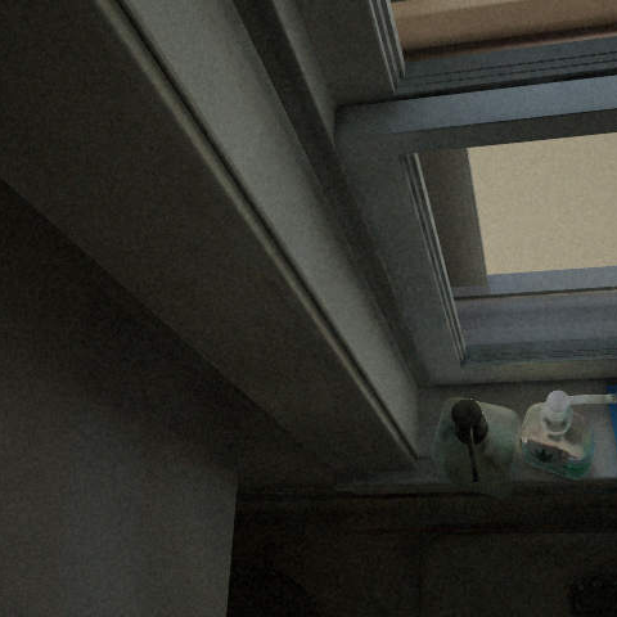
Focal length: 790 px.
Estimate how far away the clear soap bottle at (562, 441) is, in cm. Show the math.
Physical span ~ 7.0 cm
Edges: (522, 430), (593, 450)
Span in the image = sqrt((593 - 522)**2 + (450 - 430)**2) = 74 px
Depth = focal length * physical span / span in the image = 790 * 7.0 / 74 = 74.7 cm
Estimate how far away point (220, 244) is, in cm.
37.5
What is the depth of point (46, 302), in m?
0.404
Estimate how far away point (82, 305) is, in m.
0.438
